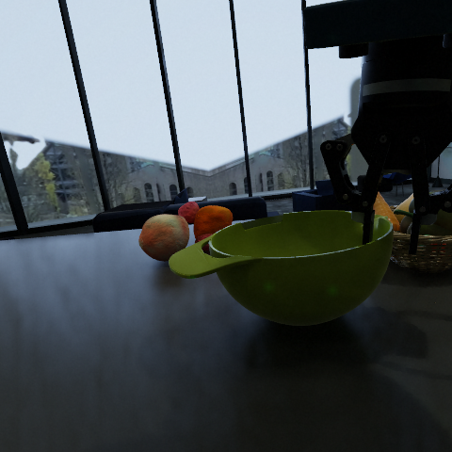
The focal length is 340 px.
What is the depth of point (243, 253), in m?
0.419
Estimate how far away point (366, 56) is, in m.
0.268
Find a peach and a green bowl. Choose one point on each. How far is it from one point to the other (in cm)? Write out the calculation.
Peach: at (156, 242), depth ~ 56.1 cm
Green bowl: at (312, 253), depth ~ 44.2 cm
Gap across the image ~ 24.0 cm
Depth gap = 56.1 - 44.2 = 11.9 cm
Straight-line distance = sqrt(gap across the image**2 + depth gap**2) = sqrt(24.0**2 + 11.9**2) = 26.8 cm
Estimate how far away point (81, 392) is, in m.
0.281
